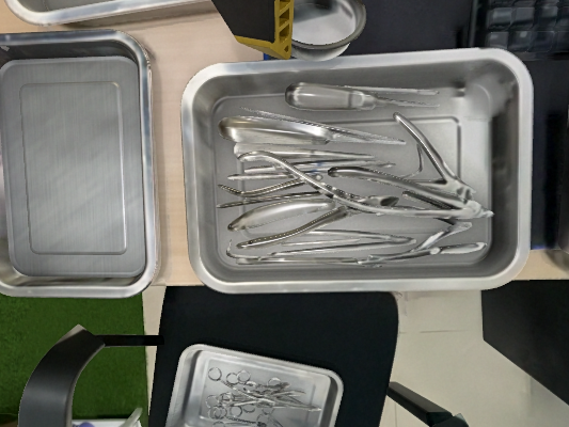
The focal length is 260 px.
The depth of the silver hand instrument @ (459,250) is 0.26m.
Out of the extraction forceps @ (459,209) and the surface at (50,385), the one further from the camera is the surface at (50,385).
When the silver scissors tray @ (261,369) and the steel hand instrument @ (361,133) are compared by camera distance, the farther is the silver scissors tray.
